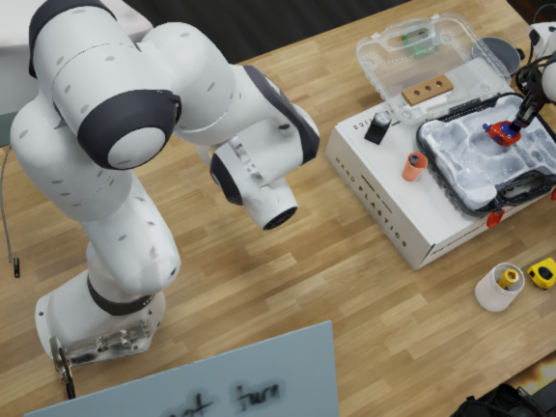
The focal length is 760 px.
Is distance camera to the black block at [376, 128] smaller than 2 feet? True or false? false
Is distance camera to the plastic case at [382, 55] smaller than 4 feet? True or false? false
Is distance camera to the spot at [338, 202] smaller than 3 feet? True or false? false
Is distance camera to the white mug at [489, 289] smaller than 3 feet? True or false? false
